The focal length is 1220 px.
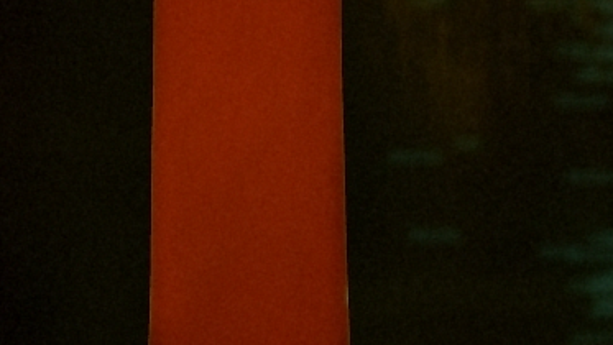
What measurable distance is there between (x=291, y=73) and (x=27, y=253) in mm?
114

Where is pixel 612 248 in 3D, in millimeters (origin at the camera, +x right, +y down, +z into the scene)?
(69, 17, 275)

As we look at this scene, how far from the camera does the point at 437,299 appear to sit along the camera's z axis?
0.257 meters

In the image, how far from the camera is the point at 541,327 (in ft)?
0.878

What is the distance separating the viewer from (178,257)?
4.76 inches

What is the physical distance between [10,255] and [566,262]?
0.121 m

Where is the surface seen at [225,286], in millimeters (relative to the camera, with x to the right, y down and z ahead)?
(-8, 11, 120)

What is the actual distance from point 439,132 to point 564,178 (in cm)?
3.3

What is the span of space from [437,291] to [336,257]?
0.459 ft

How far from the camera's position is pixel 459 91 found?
25.9 cm

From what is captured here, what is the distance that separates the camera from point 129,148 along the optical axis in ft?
0.758

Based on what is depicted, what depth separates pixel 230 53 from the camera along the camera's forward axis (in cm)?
12.6

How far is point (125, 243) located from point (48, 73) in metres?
0.035

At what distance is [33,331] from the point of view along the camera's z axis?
8.84 inches

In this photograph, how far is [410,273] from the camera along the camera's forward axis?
0.836 feet

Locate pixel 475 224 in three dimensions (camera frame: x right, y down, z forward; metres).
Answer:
(0.036, 0.011, 0.261)

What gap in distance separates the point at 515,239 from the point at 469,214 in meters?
0.013

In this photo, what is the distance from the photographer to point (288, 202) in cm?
12.1
